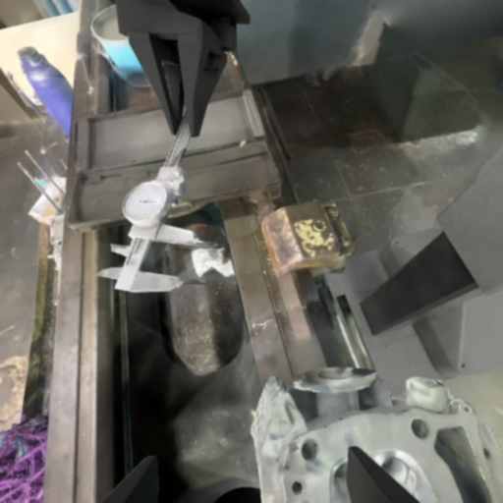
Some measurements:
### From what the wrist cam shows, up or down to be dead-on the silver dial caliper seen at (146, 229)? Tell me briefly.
Move up in the image.

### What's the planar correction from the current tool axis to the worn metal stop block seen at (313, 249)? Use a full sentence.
Move the gripper 7.6 cm to the right and 2.9 cm up.

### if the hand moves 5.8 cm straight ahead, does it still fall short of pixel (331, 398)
Yes.

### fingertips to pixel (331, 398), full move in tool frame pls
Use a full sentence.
It's 6.7 cm to the right, 7.9 cm down and 13.4 cm forward.

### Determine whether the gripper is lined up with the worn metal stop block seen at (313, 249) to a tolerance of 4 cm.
No.

